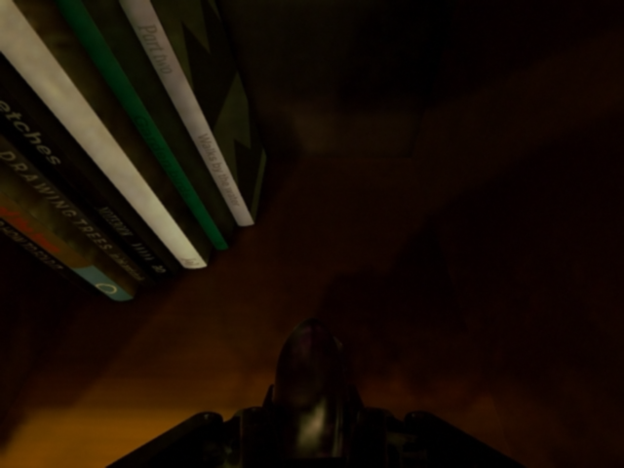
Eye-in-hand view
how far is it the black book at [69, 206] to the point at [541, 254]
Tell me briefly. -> The Euclidean distance from the black book at [69, 206] to the point at [541, 254] measures 27 cm.
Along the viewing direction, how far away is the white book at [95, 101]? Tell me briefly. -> In this image, the depth of the white book at [95, 101] is roughly 16 cm.
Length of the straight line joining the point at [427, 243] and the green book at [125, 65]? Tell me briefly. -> The point at [427, 243] and the green book at [125, 65] are 27 cm apart.
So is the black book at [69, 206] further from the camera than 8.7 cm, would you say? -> yep
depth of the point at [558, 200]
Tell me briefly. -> From the lens, the point at [558, 200] is about 14 cm away.
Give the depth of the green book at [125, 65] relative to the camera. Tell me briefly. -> The camera sees the green book at [125, 65] at a depth of 16 cm.
